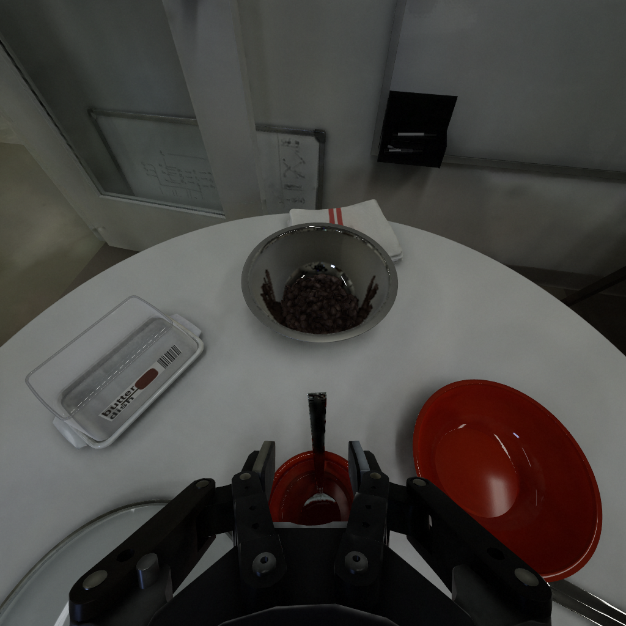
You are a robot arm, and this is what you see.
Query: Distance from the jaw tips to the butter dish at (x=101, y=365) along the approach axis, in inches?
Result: 4.5 inches
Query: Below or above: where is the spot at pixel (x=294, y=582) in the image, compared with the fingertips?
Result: below
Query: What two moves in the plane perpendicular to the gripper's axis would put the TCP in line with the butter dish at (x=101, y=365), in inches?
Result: left by 8.5 inches, then up by 1.3 inches
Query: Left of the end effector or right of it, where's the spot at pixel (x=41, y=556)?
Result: left
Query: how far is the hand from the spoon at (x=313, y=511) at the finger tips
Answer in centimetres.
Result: 13.8 centimetres
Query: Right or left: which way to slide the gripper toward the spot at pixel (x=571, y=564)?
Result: right
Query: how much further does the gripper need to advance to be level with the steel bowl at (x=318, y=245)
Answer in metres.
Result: 0.258 metres
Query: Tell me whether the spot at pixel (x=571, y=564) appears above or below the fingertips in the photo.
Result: below
